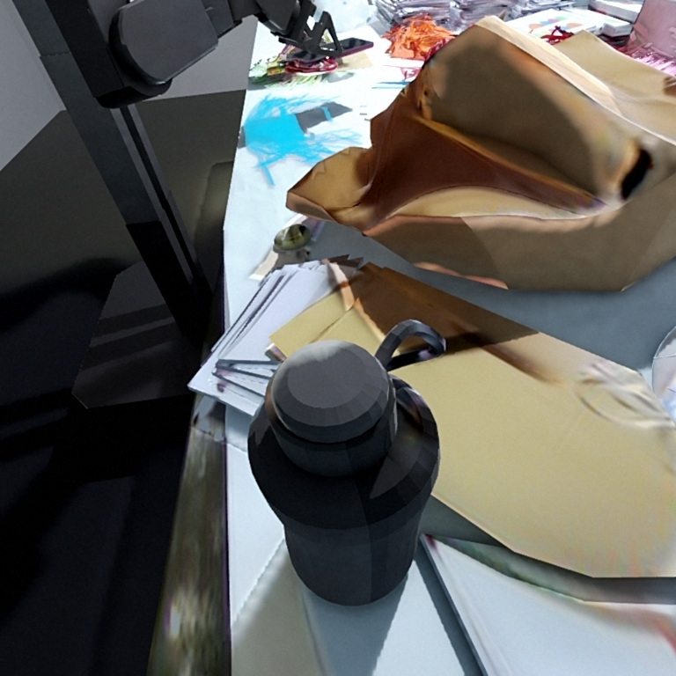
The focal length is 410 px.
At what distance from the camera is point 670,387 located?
0.36m

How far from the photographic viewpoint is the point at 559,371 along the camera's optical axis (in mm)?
357

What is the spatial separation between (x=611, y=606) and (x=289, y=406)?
0.27 meters

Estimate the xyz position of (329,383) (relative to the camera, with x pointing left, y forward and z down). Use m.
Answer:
(0.003, 0.145, 0.016)

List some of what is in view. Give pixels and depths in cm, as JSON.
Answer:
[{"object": "black water bottle", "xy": [375, 517], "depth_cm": 16.1}, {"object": "blue fringed sheet", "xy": [258, 133], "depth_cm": 83.5}, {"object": "brown bag", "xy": [444, 188], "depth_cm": 39.0}]

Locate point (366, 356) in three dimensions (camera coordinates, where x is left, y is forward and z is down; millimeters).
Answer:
(-11, 155, 7)

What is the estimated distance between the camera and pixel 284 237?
55.6 cm

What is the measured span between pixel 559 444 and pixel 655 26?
3.516ft

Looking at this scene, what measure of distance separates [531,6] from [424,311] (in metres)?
1.35

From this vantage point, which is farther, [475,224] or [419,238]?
[419,238]

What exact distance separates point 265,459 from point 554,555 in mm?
217

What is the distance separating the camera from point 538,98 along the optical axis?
14.93 inches

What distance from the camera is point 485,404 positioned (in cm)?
33.7

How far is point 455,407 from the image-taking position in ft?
1.10

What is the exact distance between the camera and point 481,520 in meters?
0.28

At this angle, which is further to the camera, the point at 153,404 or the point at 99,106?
the point at 153,404

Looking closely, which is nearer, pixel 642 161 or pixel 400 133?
pixel 642 161

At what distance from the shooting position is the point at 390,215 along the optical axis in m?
0.40
